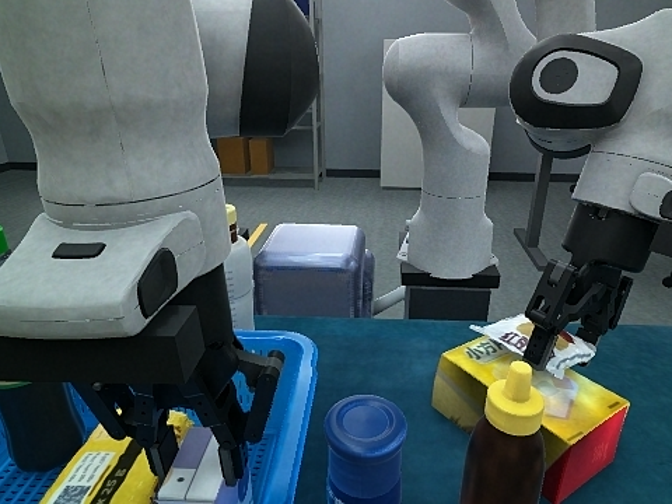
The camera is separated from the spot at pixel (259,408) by 12 inches.
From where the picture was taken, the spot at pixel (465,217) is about 30 inches away.
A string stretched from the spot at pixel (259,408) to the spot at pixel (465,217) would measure 22 inches.
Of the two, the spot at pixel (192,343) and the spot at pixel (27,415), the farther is the spot at pixel (27,415).
